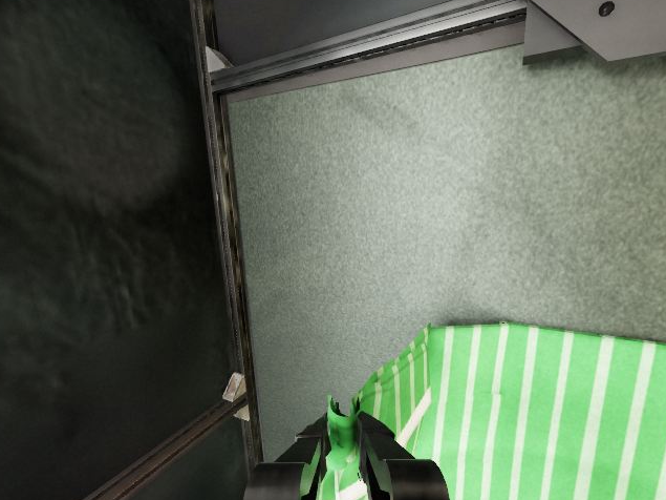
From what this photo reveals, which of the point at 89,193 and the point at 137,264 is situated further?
the point at 137,264

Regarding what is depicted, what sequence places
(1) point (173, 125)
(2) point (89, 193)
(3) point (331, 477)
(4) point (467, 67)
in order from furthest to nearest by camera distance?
(1) point (173, 125) > (2) point (89, 193) > (4) point (467, 67) > (3) point (331, 477)

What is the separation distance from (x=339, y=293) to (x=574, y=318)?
23.0 centimetres

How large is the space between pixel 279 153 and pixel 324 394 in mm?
311

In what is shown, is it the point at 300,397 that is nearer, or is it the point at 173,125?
the point at 173,125

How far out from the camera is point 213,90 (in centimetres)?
40.4

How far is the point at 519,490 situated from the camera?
12.25 inches

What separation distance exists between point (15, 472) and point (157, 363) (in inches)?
5.28

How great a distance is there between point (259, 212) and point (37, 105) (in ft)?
0.717

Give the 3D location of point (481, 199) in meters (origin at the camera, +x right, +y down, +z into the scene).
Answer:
(0.136, -0.045, 0.295)

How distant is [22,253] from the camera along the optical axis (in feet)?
0.885

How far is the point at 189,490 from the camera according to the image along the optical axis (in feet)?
1.343

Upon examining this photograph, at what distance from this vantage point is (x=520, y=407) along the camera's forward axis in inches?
11.78

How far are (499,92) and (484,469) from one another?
1.195 ft

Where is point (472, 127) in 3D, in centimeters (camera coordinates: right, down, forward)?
(12.3, -10.6, 29.0)

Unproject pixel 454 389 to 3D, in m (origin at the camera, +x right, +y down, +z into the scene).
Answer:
(0.119, 0.136, 0.305)

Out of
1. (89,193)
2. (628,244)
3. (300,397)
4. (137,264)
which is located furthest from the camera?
(300,397)

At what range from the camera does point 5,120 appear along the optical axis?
262 millimetres

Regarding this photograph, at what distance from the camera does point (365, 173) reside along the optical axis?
1.134ft

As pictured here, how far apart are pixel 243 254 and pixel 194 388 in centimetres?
18.4

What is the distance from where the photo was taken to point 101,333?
320 mm

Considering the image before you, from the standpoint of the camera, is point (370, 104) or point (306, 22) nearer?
point (370, 104)

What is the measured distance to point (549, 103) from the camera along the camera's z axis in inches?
10.30
